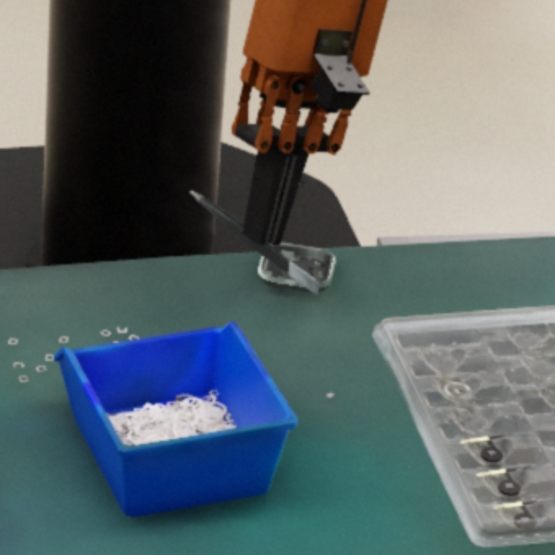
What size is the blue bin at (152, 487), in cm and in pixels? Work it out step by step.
Real size: about 13.3 cm
Edges: (83, 435), (285, 400)
Size in pixels = sqrt((285 - 83)^2 + (435 - 400)^2) = 205 px
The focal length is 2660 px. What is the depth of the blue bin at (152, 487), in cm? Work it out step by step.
Distance = focal length * real size / size in pixels = 2660 * 13.3 / 205 = 172.6 cm
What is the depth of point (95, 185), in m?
2.317
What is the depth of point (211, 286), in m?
1.856
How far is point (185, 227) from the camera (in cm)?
234.4
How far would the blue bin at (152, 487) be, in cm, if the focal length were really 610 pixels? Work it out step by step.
Distance = focal length * real size / size in pixels = 610 * 13.3 / 205 = 39.6 cm
